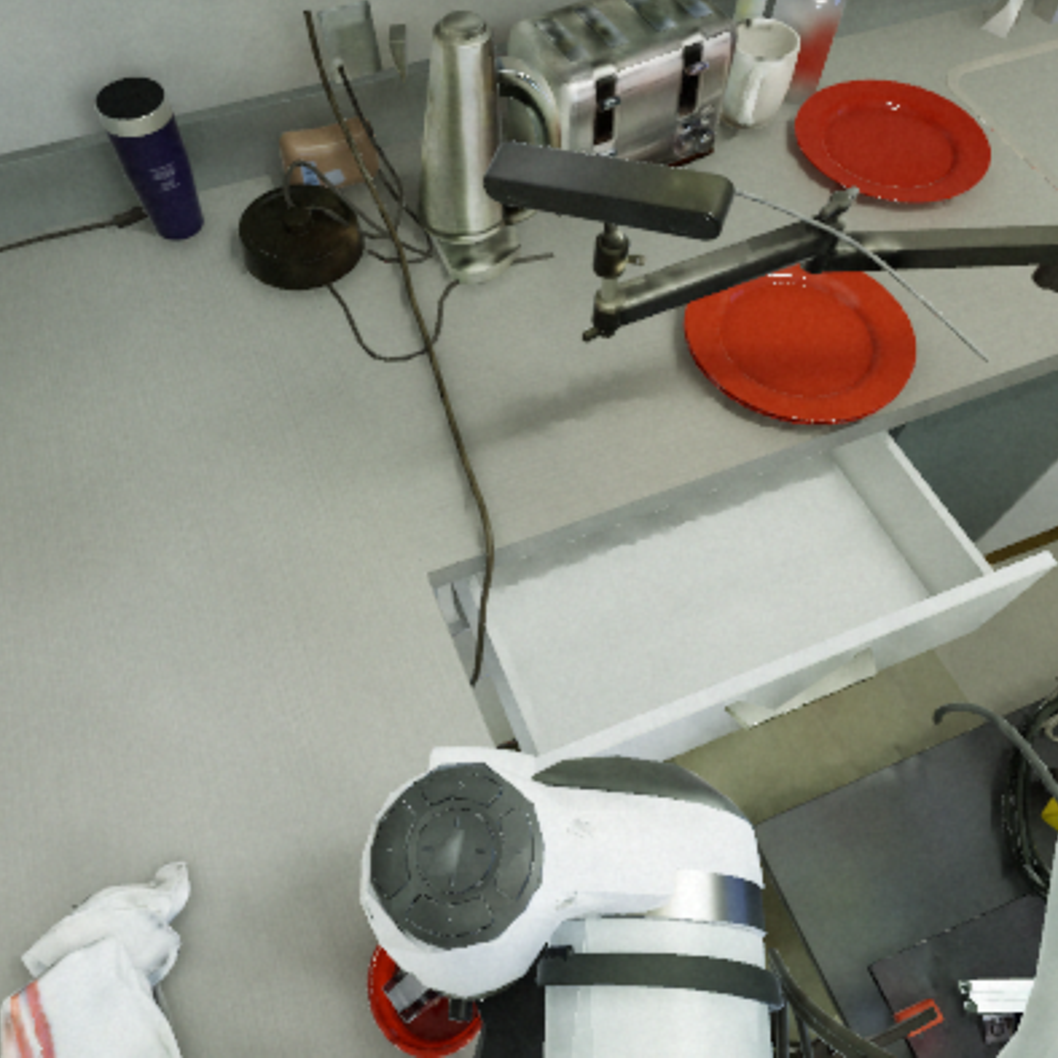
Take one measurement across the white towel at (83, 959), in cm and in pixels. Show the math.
Physical size ≈ 10.8 cm
Opposite edges: (22, 959), (173, 959)
Apparent size = 173 - 22 = 151 px
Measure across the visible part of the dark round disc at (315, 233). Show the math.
Physical size ≈ 14.5 cm
Opposite edges: (241, 250), (359, 224)
Apparent size = √((359 - 241)² + (250 - 224)²) = 121 px
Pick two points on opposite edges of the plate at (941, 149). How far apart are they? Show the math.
Physical size ≈ 26.2 cm
Opposite edges: (797, 140), (988, 140)
Apparent size = 988 - 797 = 191 px
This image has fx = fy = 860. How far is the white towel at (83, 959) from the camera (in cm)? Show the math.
Depth = focal length × physical size / apparent size = 860 × 10.8 / 151 = 61.5 cm
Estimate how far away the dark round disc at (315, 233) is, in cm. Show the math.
Depth = focal length × physical size / apparent size = 860 × 14.5 / 121 = 103.1 cm
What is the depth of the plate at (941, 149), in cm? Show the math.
Depth = focal length × physical size / apparent size = 860 × 26.2 / 191 = 118.0 cm
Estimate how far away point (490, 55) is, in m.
0.905
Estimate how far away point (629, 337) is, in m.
1.022
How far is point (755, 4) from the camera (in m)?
1.149
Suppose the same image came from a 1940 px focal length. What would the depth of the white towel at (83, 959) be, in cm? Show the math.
Depth = focal length × physical size / apparent size = 1940 × 10.8 / 151 = 138.8 cm
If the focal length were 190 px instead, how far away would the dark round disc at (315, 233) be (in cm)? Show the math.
Depth = focal length × physical size / apparent size = 190 × 14.5 / 121 = 22.8 cm
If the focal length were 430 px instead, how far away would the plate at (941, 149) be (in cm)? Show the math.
Depth = focal length × physical size / apparent size = 430 × 26.2 / 191 = 59.0 cm
